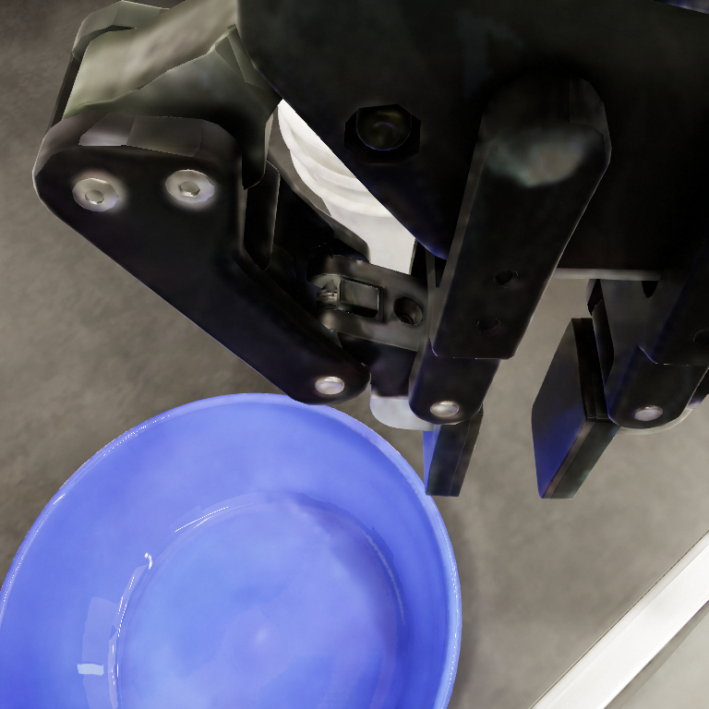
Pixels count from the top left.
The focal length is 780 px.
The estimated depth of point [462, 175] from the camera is 85 millimeters.
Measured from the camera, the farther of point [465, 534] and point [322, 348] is point [465, 534].
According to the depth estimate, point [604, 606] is 245 millimeters from the camera.
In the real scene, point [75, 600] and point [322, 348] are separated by 193 millimeters, point to point.
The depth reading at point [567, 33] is 70 millimeters.
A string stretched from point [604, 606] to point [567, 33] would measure 214 millimeters.
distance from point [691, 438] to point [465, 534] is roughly 83 millimeters
